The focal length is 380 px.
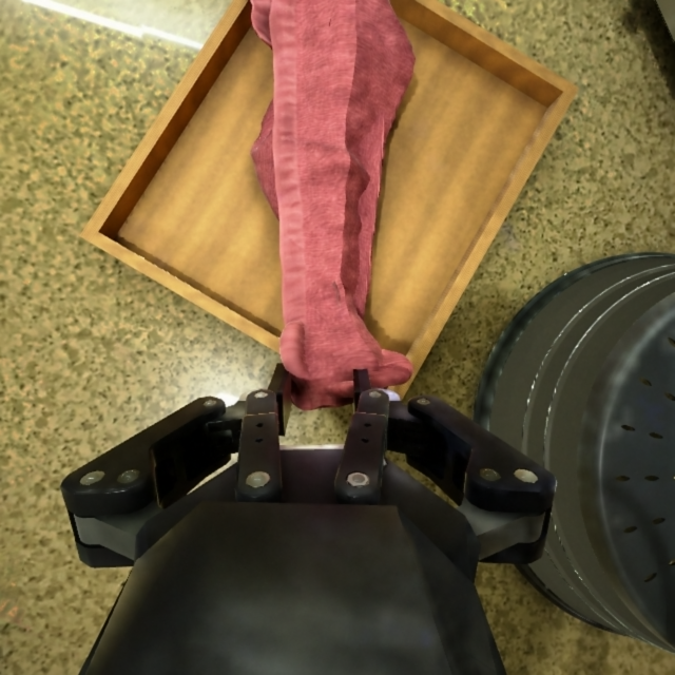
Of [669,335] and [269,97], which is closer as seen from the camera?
[669,335]

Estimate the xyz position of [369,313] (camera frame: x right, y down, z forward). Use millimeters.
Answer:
(22, -16, 255)

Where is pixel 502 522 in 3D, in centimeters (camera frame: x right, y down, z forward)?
(4.3, 4.8, 10.0)

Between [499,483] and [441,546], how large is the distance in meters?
0.027

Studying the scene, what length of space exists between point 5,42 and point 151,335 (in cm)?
22.3

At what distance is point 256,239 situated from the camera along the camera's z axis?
0.253m

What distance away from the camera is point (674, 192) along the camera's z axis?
0.914 feet

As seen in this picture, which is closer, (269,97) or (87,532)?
(87,532)

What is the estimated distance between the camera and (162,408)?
253mm

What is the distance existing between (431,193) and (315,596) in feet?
0.849

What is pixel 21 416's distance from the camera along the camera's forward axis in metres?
0.249

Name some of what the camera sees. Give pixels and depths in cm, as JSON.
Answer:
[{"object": "pink cloth", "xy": [332, 75], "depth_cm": 20.9}, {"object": "wooden tray wall", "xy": [434, 329], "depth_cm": 24.0}]

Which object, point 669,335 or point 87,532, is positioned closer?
point 87,532

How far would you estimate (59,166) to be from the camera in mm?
257

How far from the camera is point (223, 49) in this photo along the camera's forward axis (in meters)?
0.246

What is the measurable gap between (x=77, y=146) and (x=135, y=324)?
128 mm

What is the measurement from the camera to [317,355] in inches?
7.53

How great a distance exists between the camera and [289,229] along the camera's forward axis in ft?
0.703
